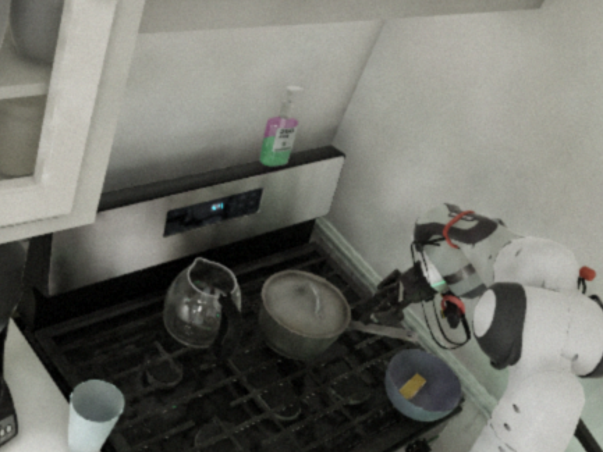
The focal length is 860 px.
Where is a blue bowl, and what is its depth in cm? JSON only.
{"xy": [429, 406], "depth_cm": 184.9}
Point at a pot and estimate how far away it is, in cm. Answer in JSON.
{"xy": [308, 349], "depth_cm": 176.6}
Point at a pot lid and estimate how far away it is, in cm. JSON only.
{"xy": [301, 294], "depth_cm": 179.6}
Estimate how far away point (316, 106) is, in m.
1.985
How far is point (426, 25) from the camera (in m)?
1.843
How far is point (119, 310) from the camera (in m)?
1.728
